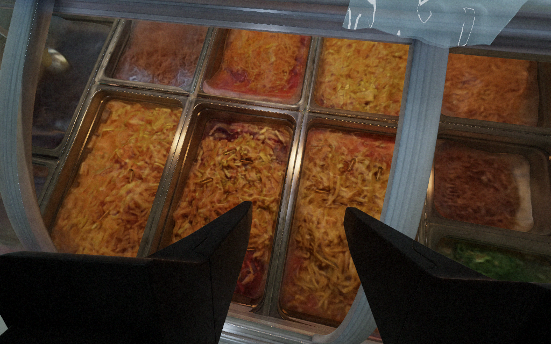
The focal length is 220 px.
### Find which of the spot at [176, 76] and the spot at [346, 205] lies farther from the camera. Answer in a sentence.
Out of the spot at [176, 76] and the spot at [346, 205], the one further from the camera is the spot at [176, 76].

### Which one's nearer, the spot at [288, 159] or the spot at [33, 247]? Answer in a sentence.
Between the spot at [288, 159] and the spot at [33, 247], the one closer to the camera is the spot at [33, 247].

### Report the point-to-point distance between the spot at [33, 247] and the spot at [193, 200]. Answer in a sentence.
A string stretched from the spot at [33, 247] to the spot at [193, 200] would measure 37.0 centimetres.

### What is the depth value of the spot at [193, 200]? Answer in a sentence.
The spot at [193, 200] appears at a camera distance of 62.1 centimetres.

